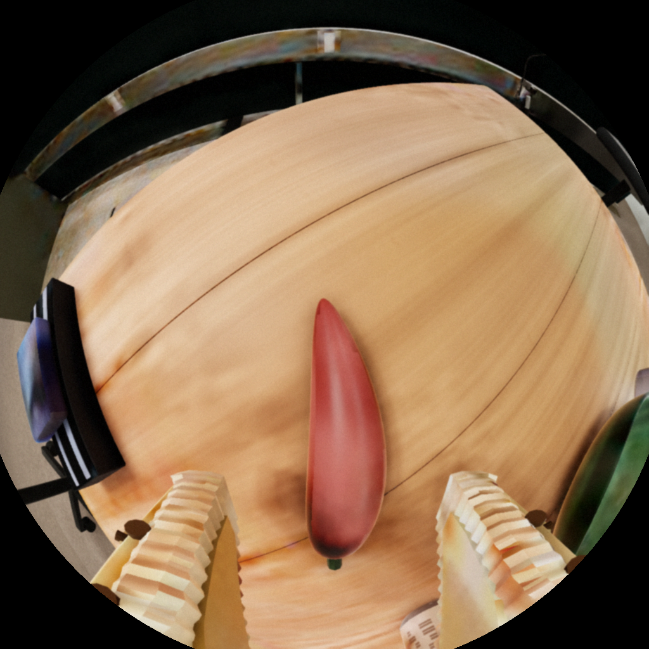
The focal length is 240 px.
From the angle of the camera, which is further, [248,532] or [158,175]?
[158,175]

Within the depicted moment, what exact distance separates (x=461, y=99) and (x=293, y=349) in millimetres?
386

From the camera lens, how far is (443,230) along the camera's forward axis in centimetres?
13.9

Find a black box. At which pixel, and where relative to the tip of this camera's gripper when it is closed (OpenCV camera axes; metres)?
(90, 455), offset (-0.152, 0.014, 0.001)

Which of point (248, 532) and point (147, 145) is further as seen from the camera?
point (147, 145)

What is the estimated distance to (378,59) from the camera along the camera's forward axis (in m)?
0.429

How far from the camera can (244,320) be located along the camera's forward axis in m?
0.127

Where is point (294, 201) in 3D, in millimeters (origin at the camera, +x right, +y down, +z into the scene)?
(-20, -80, 143)

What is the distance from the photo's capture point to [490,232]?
14.0cm

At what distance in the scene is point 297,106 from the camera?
170 millimetres

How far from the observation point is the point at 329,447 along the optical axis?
0.282 feet

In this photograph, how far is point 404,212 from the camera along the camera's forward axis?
141mm

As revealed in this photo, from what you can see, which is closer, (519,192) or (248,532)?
(248,532)

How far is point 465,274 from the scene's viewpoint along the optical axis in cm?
13.3

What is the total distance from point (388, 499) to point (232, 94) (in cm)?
125.1

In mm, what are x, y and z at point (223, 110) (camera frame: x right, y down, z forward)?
(-446, -945, 697)

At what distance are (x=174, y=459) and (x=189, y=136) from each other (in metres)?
1.285

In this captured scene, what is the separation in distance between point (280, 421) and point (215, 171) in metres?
0.187
